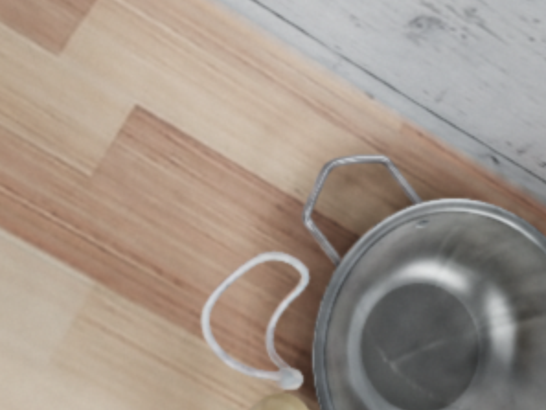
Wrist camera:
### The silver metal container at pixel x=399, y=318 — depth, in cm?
20.6

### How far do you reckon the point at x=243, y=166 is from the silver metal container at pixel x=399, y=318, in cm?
8.0

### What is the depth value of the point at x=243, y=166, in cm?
20.5

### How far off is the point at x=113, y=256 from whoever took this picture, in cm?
19.0

